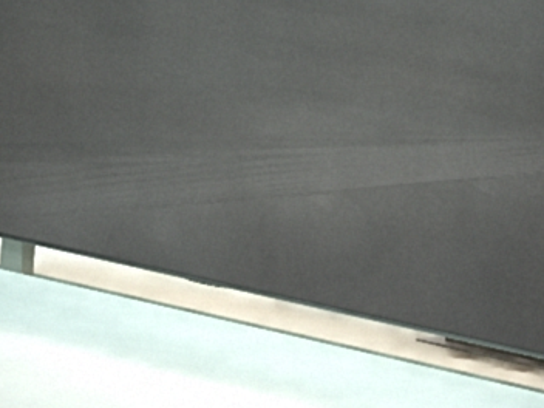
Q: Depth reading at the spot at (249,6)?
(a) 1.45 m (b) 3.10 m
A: b
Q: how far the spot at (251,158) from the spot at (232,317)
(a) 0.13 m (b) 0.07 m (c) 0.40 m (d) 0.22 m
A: a
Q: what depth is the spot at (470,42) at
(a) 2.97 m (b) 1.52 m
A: a
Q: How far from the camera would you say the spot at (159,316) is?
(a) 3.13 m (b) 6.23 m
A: a
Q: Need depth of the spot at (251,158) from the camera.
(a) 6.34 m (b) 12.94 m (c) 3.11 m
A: c
